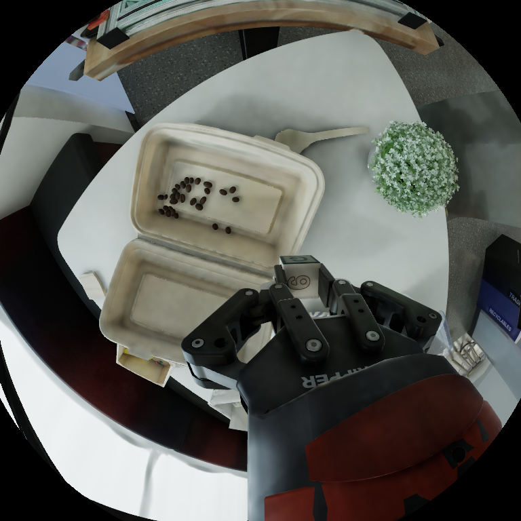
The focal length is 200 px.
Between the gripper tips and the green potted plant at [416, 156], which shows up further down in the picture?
the gripper tips
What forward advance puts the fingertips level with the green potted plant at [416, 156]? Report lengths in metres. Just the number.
0.013
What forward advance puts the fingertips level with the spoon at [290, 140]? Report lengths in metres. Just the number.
0.126
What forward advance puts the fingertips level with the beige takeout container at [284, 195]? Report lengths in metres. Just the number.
0.132
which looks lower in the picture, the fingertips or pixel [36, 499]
pixel [36, 499]
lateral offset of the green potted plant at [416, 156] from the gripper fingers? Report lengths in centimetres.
12.6 to the right
